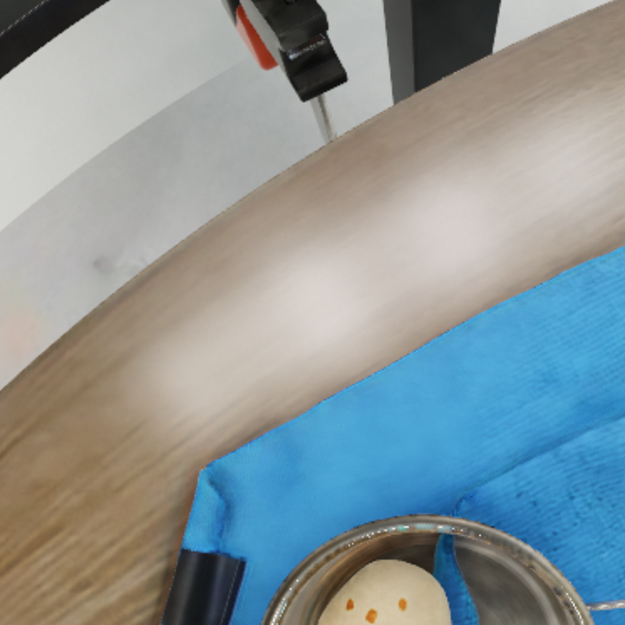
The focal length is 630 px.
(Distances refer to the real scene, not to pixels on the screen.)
line length pixel (620, 439) to pixel (550, 602)	5.4 cm
measured depth of pixel (428, 7)	39.5 cm
camera depth of pixel (550, 602)	16.4 cm
pixel (620, 439) distance to camera	16.7 cm
pixel (399, 126) depth (from camera)	21.8 cm
real distance pixel (399, 126) to pixel (428, 7)	23.2 cm
